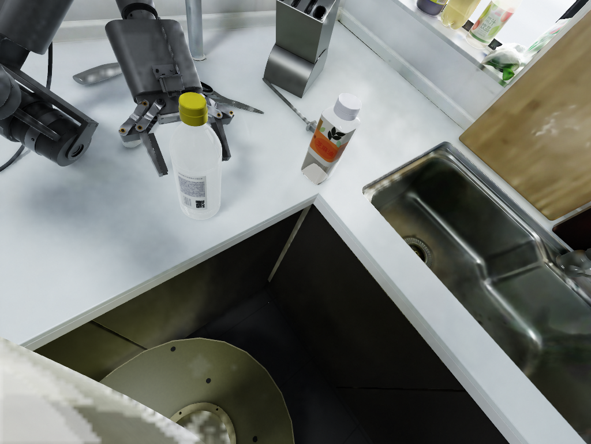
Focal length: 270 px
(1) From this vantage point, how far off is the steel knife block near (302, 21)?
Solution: 56.5cm
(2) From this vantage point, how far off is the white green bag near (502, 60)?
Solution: 71.2cm
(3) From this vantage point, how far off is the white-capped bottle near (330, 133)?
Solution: 45.3cm
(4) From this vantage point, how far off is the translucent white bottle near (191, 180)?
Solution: 35.7cm
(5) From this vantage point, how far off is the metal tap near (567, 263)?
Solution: 63.8cm
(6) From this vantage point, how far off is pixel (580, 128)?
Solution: 60.6cm
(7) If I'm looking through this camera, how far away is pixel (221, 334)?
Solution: 112.1cm
